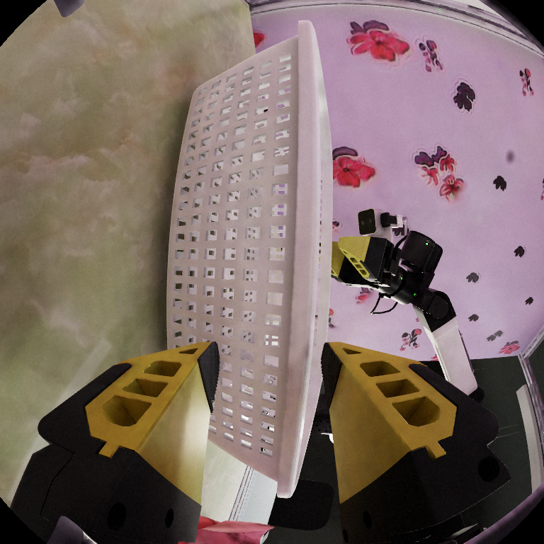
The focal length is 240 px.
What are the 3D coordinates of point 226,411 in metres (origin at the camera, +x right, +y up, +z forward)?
(-0.041, -0.126, 0.193)

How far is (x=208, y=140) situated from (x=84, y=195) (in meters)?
0.133

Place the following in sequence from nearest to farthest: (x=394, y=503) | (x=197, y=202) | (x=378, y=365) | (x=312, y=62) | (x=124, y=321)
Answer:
(x=394, y=503), (x=378, y=365), (x=312, y=62), (x=124, y=321), (x=197, y=202)

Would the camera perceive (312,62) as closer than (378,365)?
No

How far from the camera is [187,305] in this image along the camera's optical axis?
0.142 metres

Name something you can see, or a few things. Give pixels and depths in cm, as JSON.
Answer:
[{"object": "white plastic bin", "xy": [304, 136], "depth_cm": 9.3}]

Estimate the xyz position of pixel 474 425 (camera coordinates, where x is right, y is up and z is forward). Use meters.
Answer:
(0.042, -0.032, 0.031)

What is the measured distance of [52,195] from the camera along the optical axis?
0.074 metres

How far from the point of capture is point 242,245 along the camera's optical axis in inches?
4.78

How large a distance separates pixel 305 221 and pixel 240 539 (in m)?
0.274

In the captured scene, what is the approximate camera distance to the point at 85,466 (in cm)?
2.2

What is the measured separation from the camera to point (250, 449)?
0.396 feet

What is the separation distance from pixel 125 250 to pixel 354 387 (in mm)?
136

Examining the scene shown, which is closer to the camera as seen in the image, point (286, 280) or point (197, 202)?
point (286, 280)

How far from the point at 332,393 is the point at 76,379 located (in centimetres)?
12.4

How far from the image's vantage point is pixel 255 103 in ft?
0.393

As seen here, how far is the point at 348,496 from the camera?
5.2 cm

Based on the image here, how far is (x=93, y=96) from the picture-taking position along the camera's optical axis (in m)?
0.081
